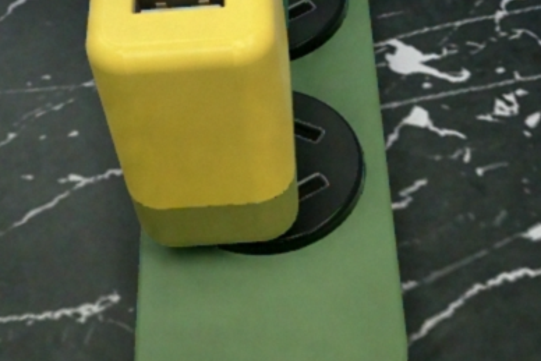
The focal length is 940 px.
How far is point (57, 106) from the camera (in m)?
0.220
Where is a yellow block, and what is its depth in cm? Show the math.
Position in the image: (222, 158)
Edges: (107, 121), (292, 110)
Size in pixels = sqrt((292 - 107)^2 + (121 - 110)^2) = 185 px
Real size ≈ 2.7 cm
Depth = focal length * real size / size in pixels = 940 * 2.7 / 185 = 13.7 cm
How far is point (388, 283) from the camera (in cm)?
16.0
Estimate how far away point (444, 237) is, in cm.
19.8
